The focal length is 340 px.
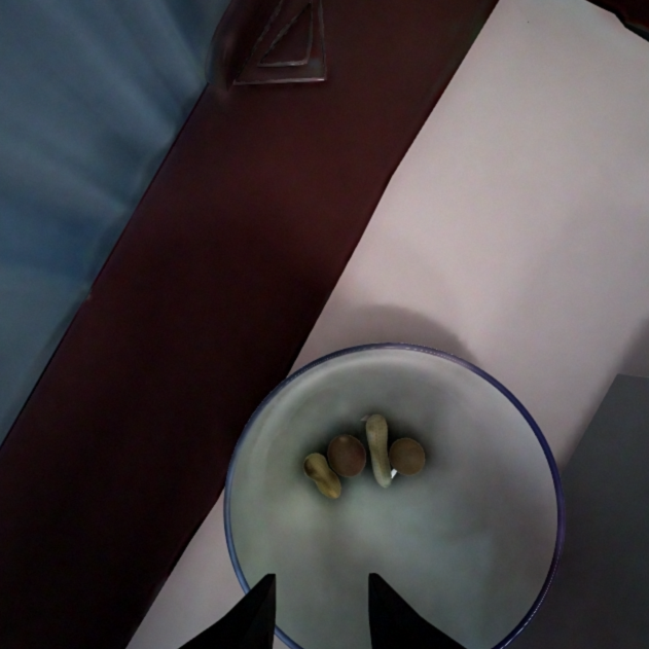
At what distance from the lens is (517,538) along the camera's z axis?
152 mm

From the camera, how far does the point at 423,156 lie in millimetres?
216

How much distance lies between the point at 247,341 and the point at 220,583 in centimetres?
15.0

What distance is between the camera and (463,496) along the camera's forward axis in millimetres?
184

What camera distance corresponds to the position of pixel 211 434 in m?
0.217

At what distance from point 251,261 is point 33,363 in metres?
0.172

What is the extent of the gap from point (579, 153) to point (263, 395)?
0.246 meters

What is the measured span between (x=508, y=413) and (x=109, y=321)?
0.235 metres

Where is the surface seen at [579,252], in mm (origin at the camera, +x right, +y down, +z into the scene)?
(155, -44, 209)

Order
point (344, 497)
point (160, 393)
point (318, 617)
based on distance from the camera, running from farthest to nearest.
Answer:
point (160, 393) → point (344, 497) → point (318, 617)

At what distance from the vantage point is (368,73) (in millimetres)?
221

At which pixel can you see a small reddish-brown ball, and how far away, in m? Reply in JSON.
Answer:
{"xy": [348, 451], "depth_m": 0.185}

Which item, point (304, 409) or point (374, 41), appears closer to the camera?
point (304, 409)

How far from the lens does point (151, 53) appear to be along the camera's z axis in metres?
0.194

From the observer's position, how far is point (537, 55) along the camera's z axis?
0.699 feet

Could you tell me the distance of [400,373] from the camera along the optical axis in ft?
0.597

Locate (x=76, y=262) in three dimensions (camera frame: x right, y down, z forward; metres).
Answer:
(-0.162, -0.040, 0.223)

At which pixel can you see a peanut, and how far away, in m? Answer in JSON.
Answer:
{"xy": [380, 451], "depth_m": 0.193}

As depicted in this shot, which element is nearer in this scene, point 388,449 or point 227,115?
point 388,449
